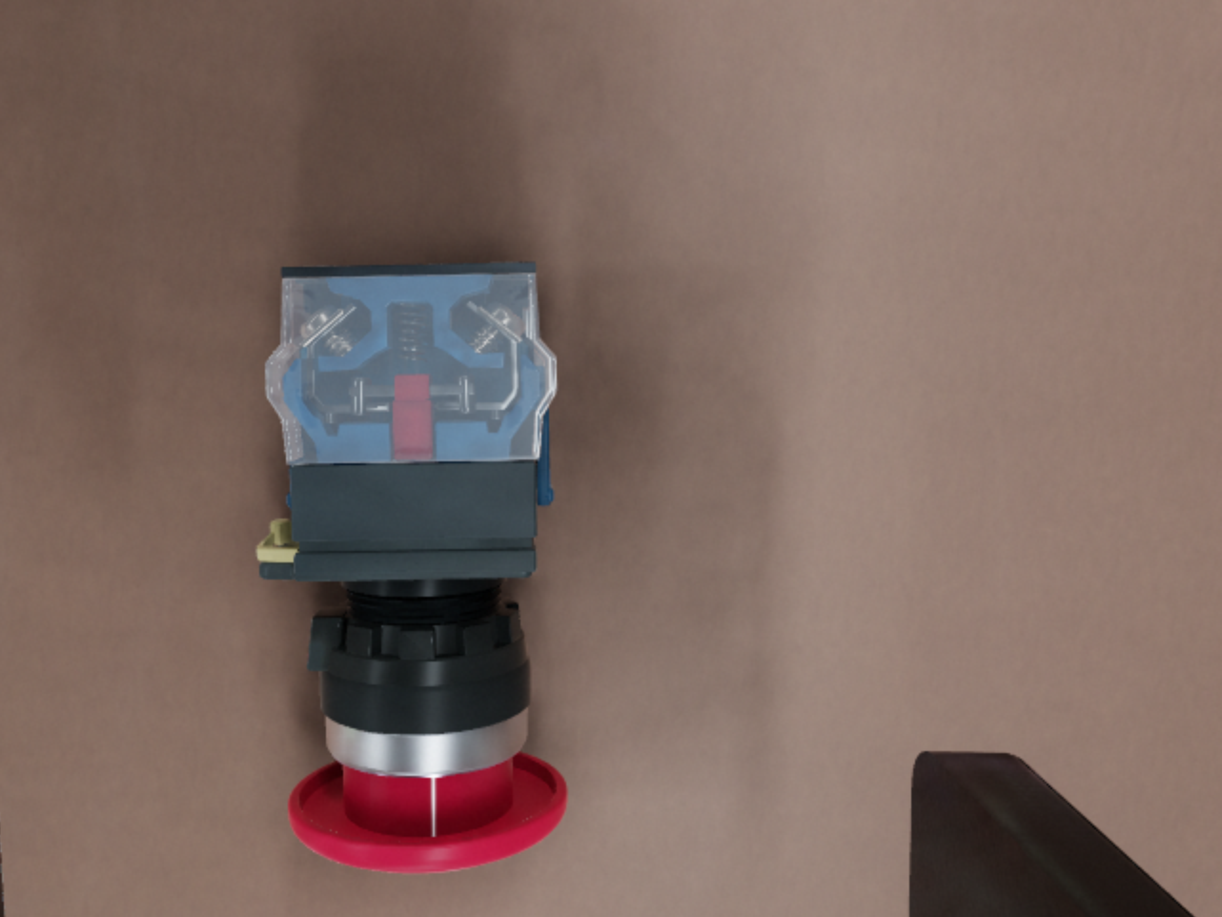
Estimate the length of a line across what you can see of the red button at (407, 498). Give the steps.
True size ≈ 7.5 cm
Endpoints: (401, 265), (418, 872)
Size in pixels = √((418 − 401)² + (872 − 265)²) = 607 px
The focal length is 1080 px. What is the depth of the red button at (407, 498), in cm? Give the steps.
Distance = focal length × true size / size in pixels = 1080 × 7.5 / 607 = 13.3 cm
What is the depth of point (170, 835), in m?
0.174
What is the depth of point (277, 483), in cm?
16.8
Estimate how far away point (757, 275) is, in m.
0.164
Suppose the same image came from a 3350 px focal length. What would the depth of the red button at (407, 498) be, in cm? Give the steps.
Distance = focal length × true size / size in pixels = 3350 × 7.5 / 607 = 41.4 cm
